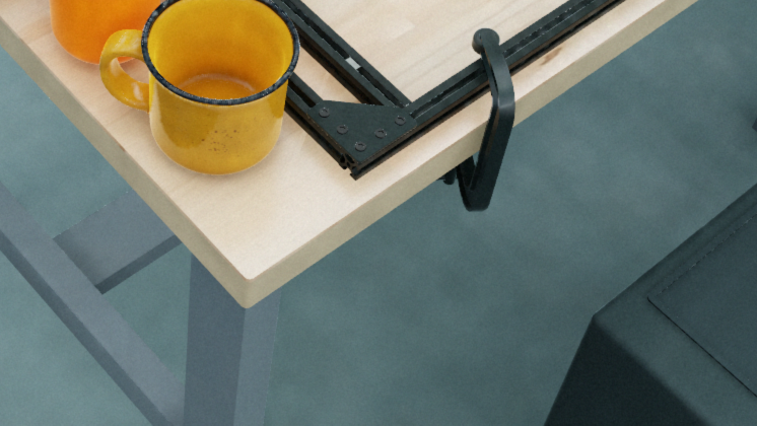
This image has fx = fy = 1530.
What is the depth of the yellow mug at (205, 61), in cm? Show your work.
Real size ≈ 13.1 cm
Opposite edges: (156, 7), (276, 141)
Size in the image = sqrt((276 - 156)^2 + (141 - 7)^2) = 180 px
Depth = focal length * real size / size in the image = 1530 * 13.1 / 180 = 111.3 cm
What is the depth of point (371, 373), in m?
1.974
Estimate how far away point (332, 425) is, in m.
1.924
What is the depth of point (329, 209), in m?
1.109
